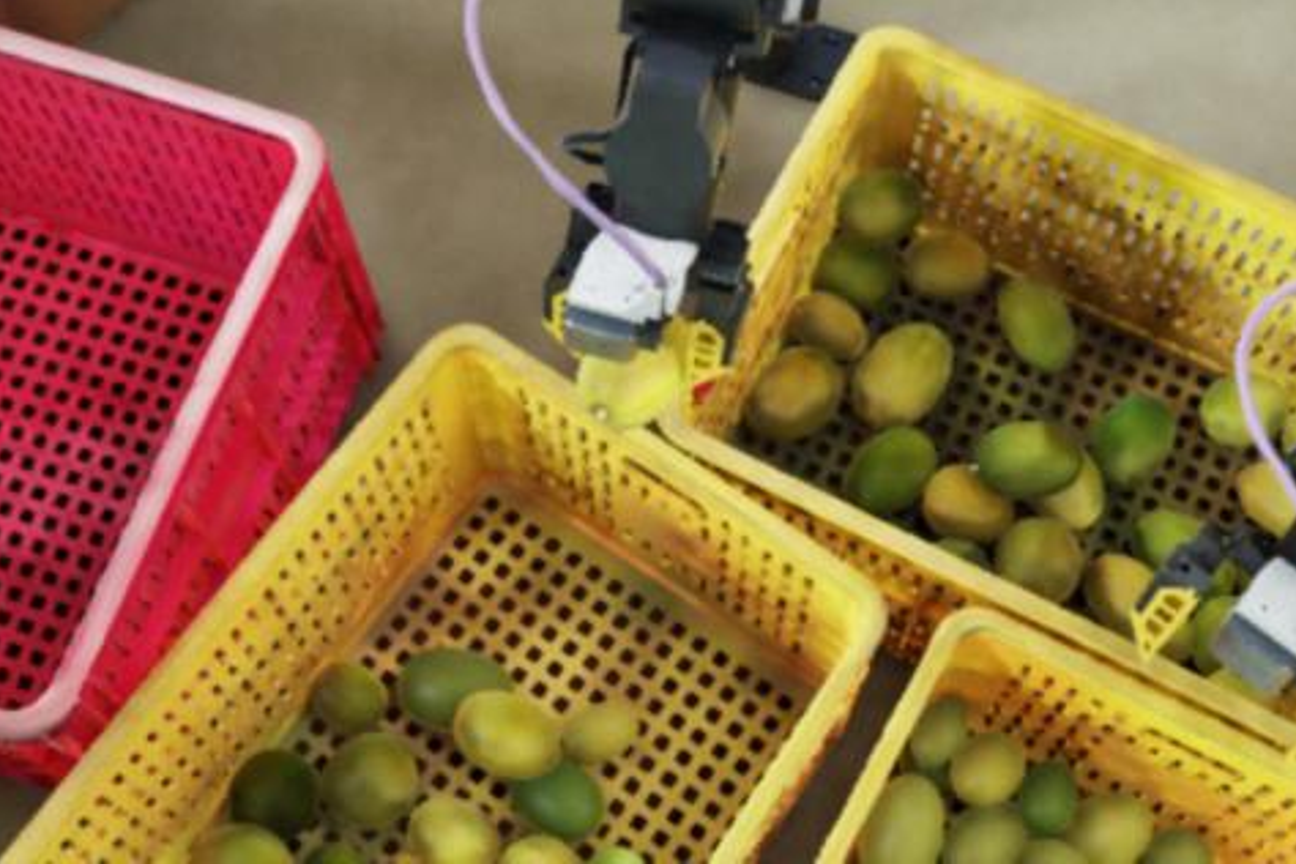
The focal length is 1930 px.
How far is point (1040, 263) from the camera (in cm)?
153.1
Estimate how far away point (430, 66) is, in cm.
162.9
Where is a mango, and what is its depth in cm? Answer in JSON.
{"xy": [895, 203], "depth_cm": 147.8}
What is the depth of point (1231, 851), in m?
1.351
